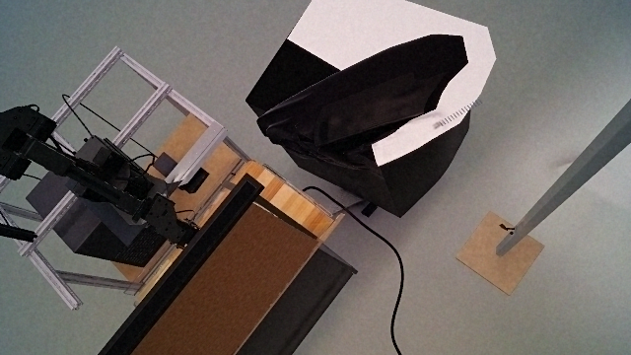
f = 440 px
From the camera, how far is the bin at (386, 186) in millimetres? 1137 mm
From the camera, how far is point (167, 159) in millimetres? 1457 mm
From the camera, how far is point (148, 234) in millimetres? 1305 mm
